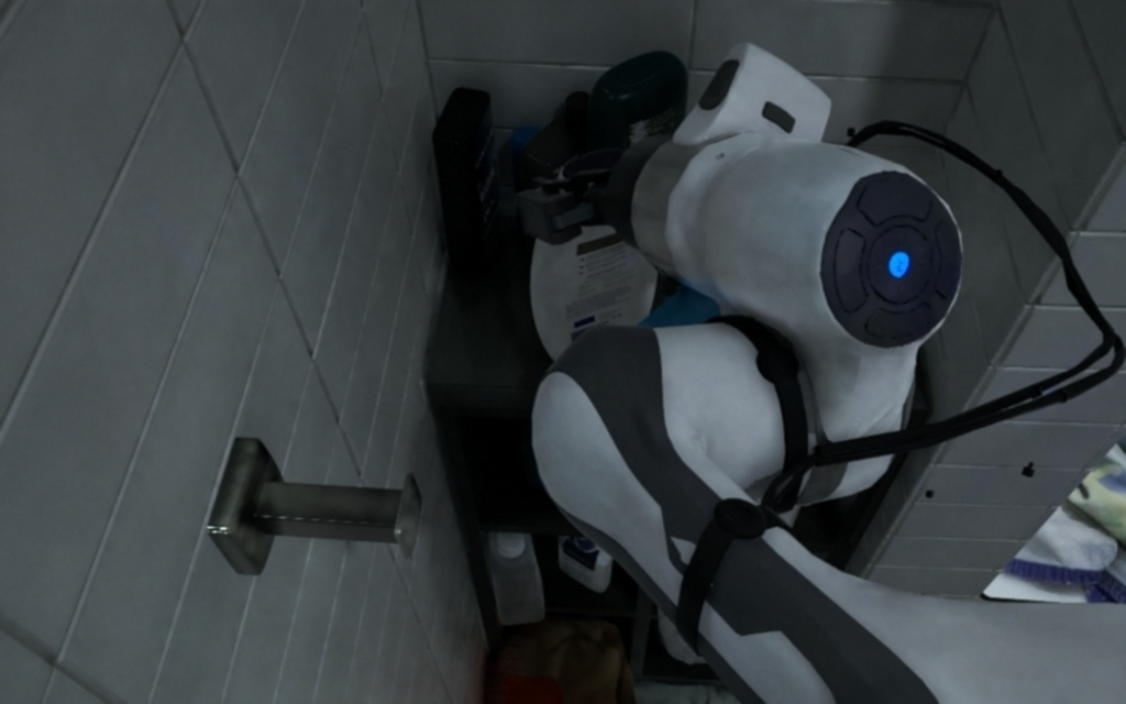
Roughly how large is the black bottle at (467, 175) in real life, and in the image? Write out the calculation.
Actual span ~ 15.9 cm
Edge pixels: (458, 88), (476, 261)
Span in the image = sqrt((476 - 458)**2 + (261 - 88)**2) = 174 px
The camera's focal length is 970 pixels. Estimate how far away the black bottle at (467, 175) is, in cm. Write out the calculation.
Depth = focal length * actual span / span in the image = 970 * 15.9 / 174 = 88.6 cm
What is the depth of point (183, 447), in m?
0.40
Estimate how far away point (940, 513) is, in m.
0.92
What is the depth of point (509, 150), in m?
0.91
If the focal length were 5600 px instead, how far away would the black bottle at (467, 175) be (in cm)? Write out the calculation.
Depth = focal length * actual span / span in the image = 5600 * 15.9 / 174 = 511.7 cm
